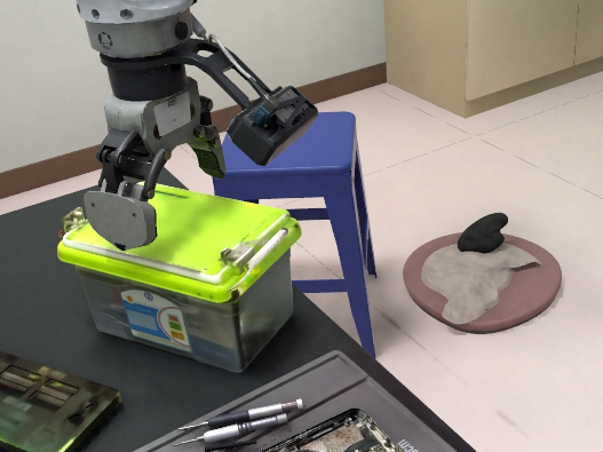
[INFO] the spot at (87, 53) distance from the precision screwdriver at pixel (213, 434) (mm): 2103
[INFO] the spot at (213, 71) distance from viewpoint (mm): 593
[INFO] depth excess of the spot at (87, 53) over the precision screwdriver at pixel (213, 434) (mm): 1904
[INFO] farther target (the spot at (57, 393), the spot at (271, 115)): spot at (57, 393)
[INFO] the spot at (57, 393) → the spot at (291, 177) length (mm): 944
[INFO] the spot at (291, 177) camera range (mm): 1565
[INFO] camera depth of the spot at (105, 390) (mm): 661
